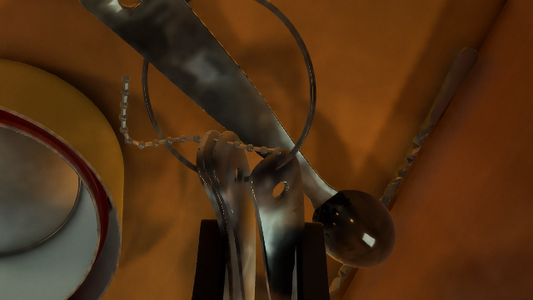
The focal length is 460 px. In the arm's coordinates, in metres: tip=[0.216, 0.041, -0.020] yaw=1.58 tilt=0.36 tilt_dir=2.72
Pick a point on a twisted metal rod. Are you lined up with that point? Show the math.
Twisted metal rod: pixel (455, 75)
Spot straight below the gripper: (238, 138)
Error right in the picture ≈ 0.080 m
Error up in the picture ≈ 0.021 m
Picture right, in the arm's axes = (cos(yaw), sin(yaw)) = (cos(1.58), sin(1.58)) = (-0.009, 1.000)
Picture up, in the arm's axes = (-sin(yaw), cos(yaw)) = (-1.000, -0.009)
Move = error right × picture right + error up × picture up = 0.080 × (-0.009, 1.000) + 0.021 × (-1.000, -0.009) = (-0.022, 0.080) m
Target = tip + move = (0.216, 0.041) + (-0.022, 0.080) = (0.194, 0.121) m
Length of the move = √((-0.022)² + 0.080²) = 0.083 m
Lined up (within 0.02 m)? 0.083 ≥ 0.02, so no
